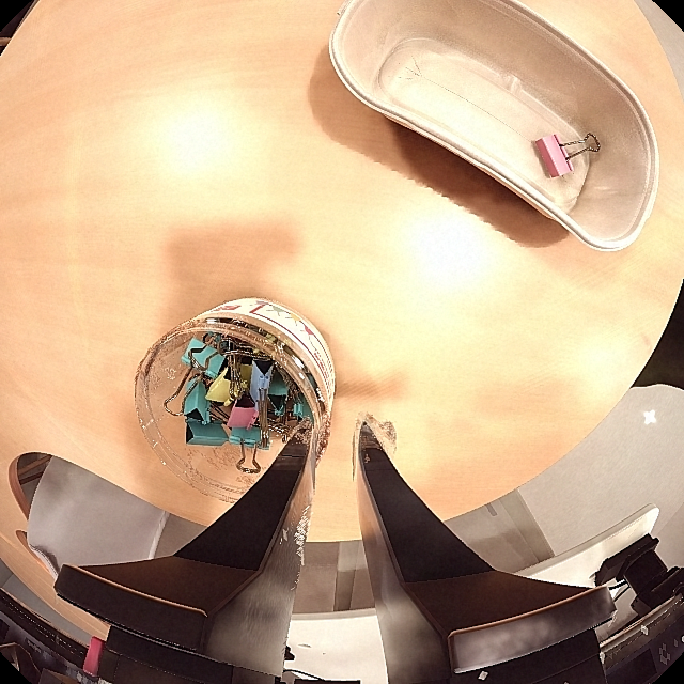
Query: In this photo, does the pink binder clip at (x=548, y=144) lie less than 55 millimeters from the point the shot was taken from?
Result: no
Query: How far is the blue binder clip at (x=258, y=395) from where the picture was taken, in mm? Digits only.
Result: 167
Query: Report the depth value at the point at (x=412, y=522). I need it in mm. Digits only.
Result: 55
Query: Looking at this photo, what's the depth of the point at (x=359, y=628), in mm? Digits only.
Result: 308
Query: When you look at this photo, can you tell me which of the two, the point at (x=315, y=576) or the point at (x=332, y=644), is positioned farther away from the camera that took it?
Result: point at (x=315, y=576)
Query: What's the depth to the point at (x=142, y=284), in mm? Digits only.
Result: 187
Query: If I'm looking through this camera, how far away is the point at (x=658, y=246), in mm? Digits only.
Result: 156
